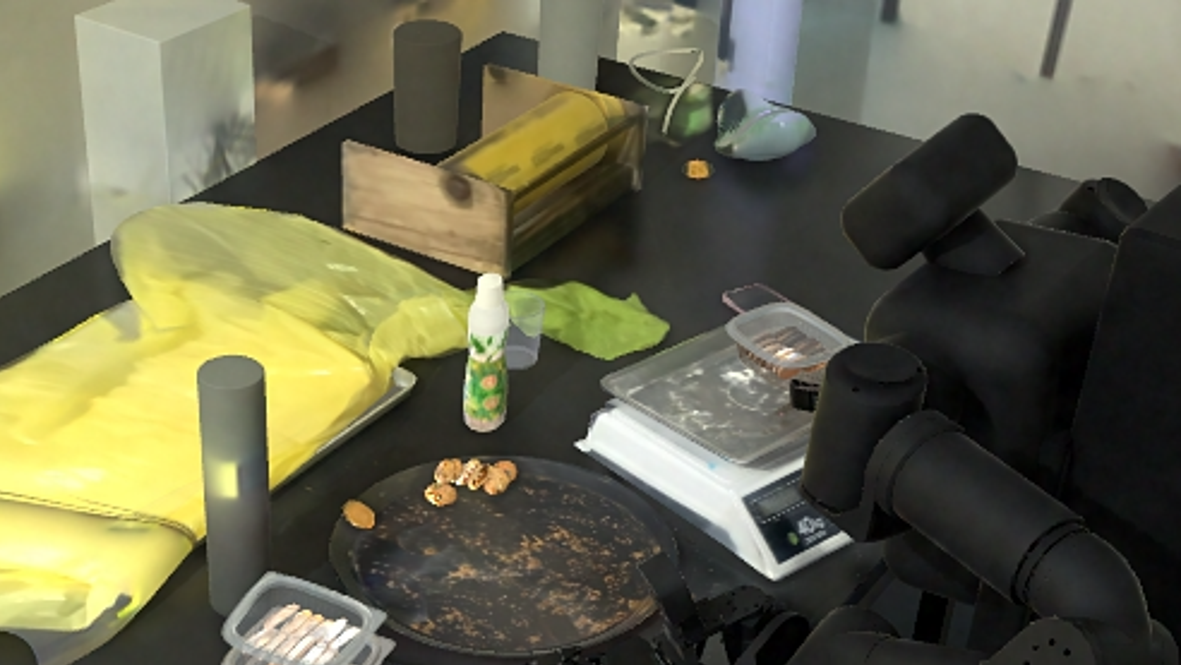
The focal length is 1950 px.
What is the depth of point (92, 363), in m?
2.580
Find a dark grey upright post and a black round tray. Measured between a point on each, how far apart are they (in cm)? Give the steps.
Dark grey upright post: at (234, 570), depth ≈ 215.4 cm
Black round tray: at (500, 596), depth ≈ 223.1 cm
Difference in the image plane ≈ 30.0 cm
Depth difference = 223.1 - 215.4 = 7.7 cm
Total distance = √(difference in the image plane² + depth difference²) = √(30.0² + 7.7²) = 31.0 cm
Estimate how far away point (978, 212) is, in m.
1.770
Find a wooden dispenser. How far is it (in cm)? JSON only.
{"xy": [476, 214], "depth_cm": 283.1}
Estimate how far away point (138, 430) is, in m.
2.428
